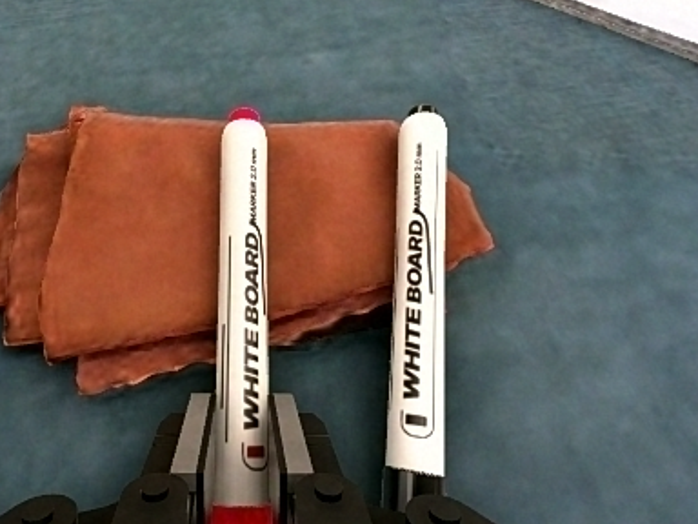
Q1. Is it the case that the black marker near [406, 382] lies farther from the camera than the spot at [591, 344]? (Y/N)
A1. N.

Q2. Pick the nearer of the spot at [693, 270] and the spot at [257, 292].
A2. spot at [257, 292]

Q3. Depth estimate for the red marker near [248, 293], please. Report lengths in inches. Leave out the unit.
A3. 4.9

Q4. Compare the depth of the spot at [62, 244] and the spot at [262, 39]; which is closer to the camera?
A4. spot at [62, 244]

